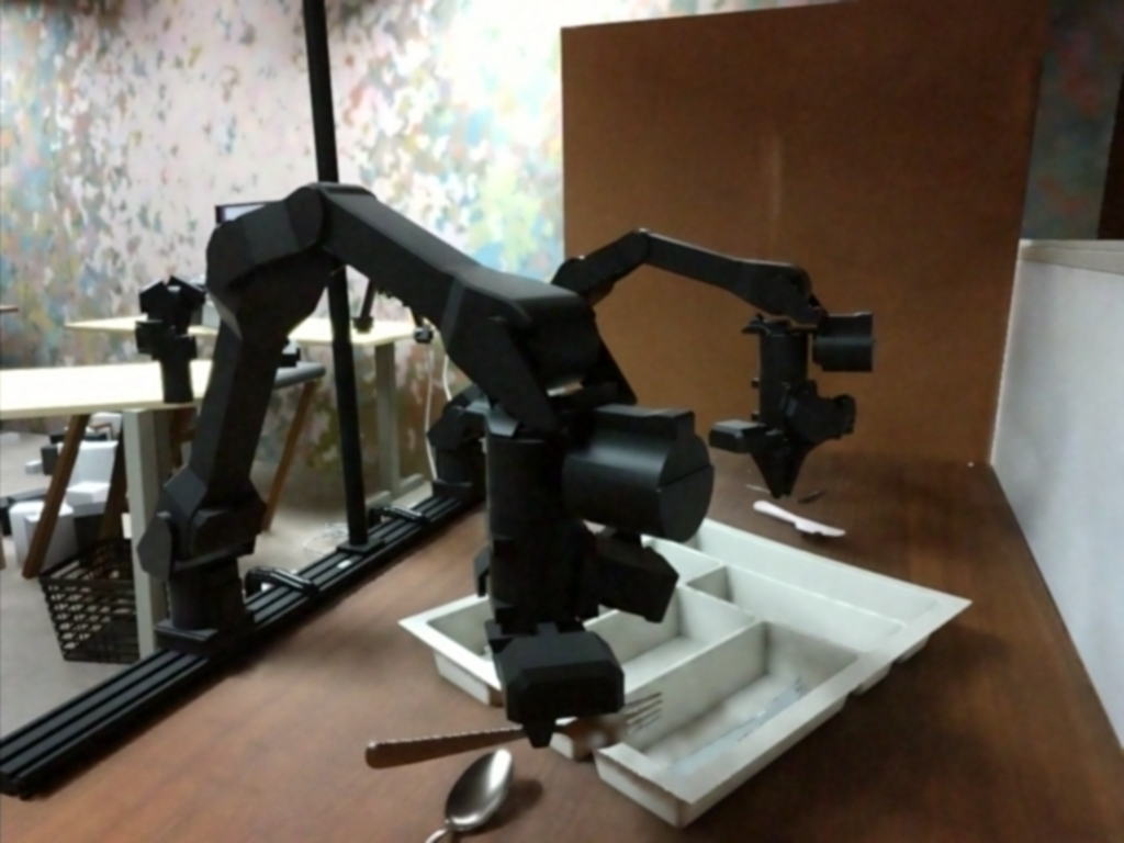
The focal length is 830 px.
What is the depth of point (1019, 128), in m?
1.319
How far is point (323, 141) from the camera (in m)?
0.886
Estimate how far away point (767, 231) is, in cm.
150.4
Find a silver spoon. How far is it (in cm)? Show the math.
Position in the image: (473, 796)
Edge pixels: (452, 831), (506, 751)
Apparent span = sqrt((506 - 452)^2 + (831 - 751)^2) = 97 px
True span ≈ 6.6 cm
Distance from the camera = focal length * true span / apparent span = 830 * 6.6 / 97 = 56.5 cm
